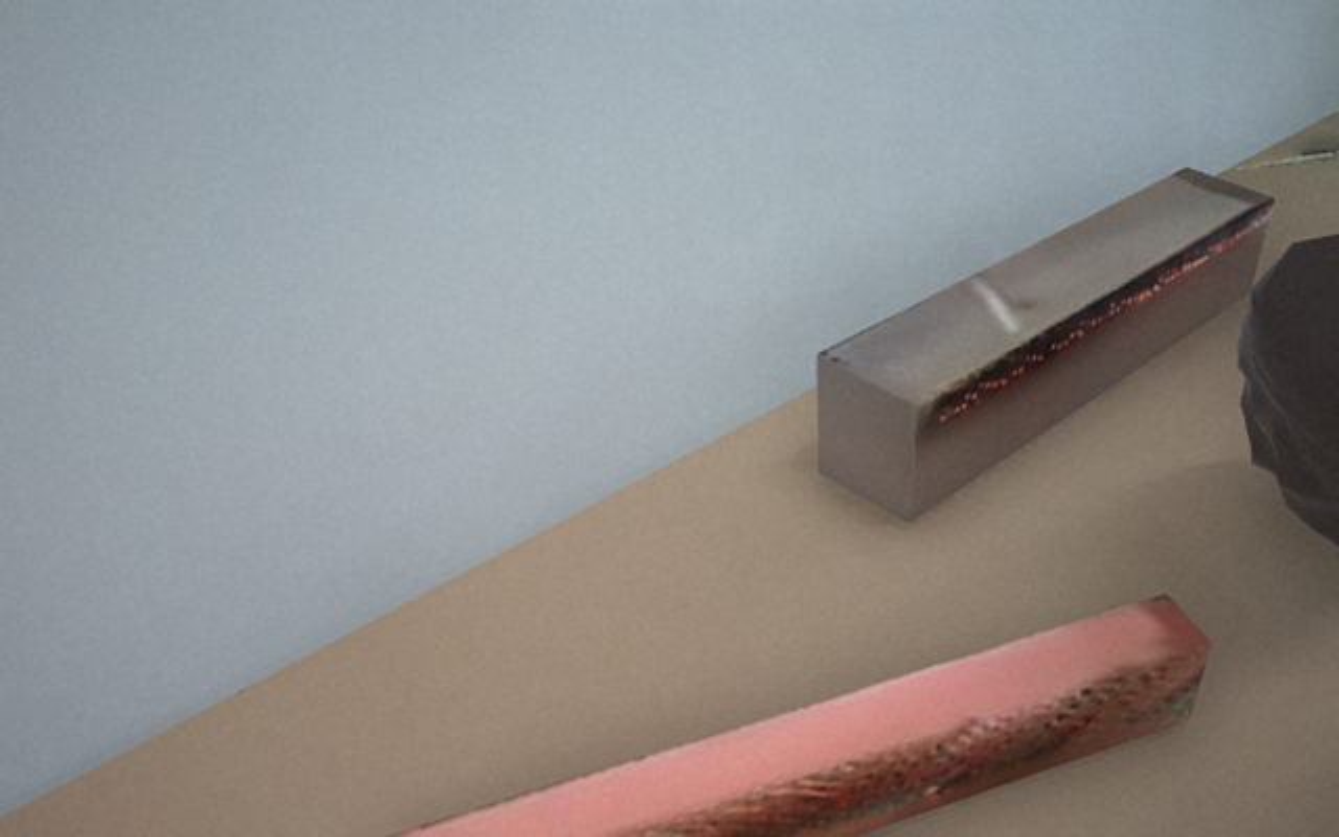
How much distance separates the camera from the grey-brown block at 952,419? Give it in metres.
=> 0.201 m
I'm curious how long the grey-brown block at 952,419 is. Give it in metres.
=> 0.117 m
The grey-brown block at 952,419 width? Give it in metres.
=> 0.036 m
